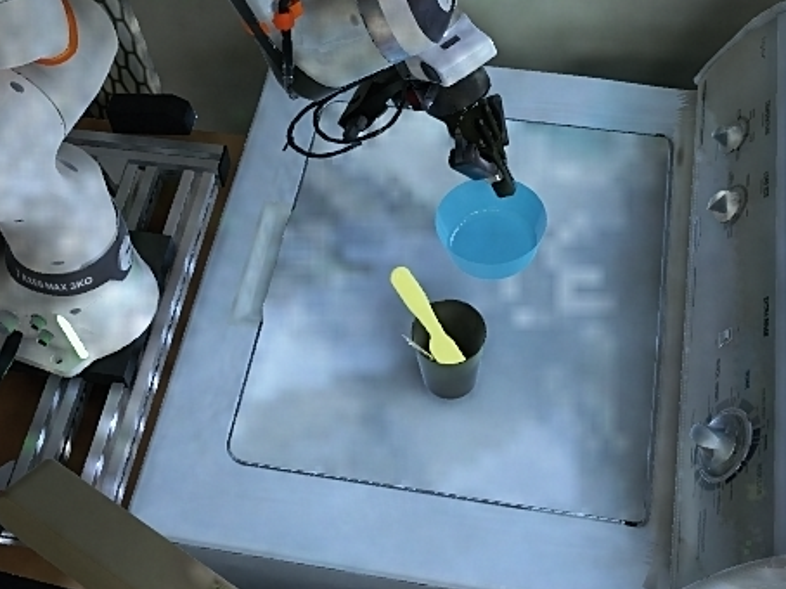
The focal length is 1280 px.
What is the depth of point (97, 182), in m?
1.234
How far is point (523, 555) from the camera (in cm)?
126.1
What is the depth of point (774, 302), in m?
1.245
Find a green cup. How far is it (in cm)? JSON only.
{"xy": [468, 338], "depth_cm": 135.7}
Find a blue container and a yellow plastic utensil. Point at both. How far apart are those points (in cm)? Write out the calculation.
Blue container: pixel (496, 229), depth ≈ 142.0 cm
Yellow plastic utensil: pixel (440, 347), depth ≈ 132.8 cm
Difference across the image ≈ 13.7 cm
Depth difference = 142.0 - 132.8 = 9.2 cm
Distance = √(difference across the image² + depth difference²) = √(13.7² + 9.2²) = 16.5 cm
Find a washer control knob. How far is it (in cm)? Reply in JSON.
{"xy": [712, 442], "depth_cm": 118.6}
